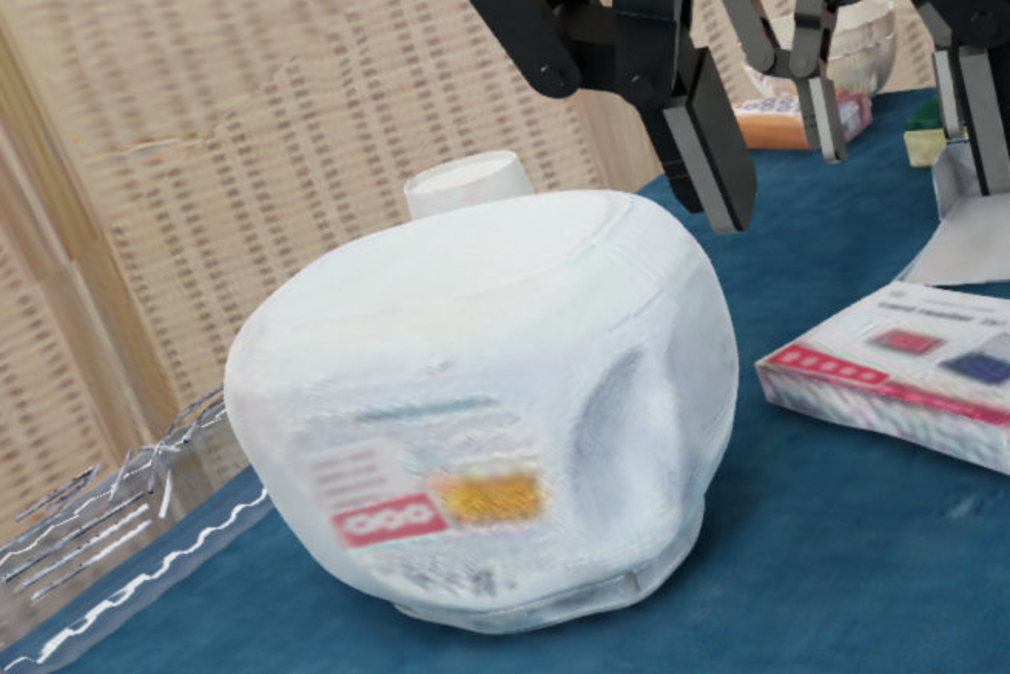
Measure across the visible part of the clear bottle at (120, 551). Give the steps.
Real size: about 5.1 cm
Edge pixels: (80, 495), (155, 599)
Size in pixels = sqrt((155 - 80)^2 + (599 - 495)^2) = 128 px
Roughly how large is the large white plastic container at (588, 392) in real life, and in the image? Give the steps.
Real size: about 16.6 cm
Edge pixels: (260, 478), (738, 359)
Size in pixels = sqrt((738 - 260)^2 + (478 - 359)^2) = 493 px
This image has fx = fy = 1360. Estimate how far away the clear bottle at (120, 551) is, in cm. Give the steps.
Distance from the camera = focal length * real size / size in pixels = 1360 * 5.1 / 128 = 54.2 cm
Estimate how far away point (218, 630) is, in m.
0.52
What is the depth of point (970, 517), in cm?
45.7
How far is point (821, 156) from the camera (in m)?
0.91
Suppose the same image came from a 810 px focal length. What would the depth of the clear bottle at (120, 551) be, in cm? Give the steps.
Distance from the camera = focal length * real size / size in pixels = 810 * 5.1 / 128 = 32.3 cm
